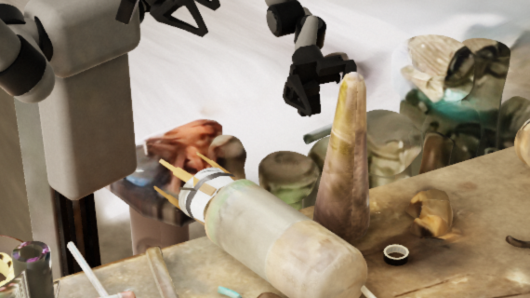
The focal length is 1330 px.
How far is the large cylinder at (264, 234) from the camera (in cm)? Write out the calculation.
Physical size ≈ 32.9 cm
Edges: (210, 198), (358, 297)
Apparent size = √((358 − 210)² + (297 − 198)²) = 178 px
Distance from the camera = focal length × physical size / apparent size = 1330 × 32.9 / 178 = 245.8 cm
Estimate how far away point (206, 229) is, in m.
2.411
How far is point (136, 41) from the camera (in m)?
2.460
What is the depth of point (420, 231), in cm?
247.5
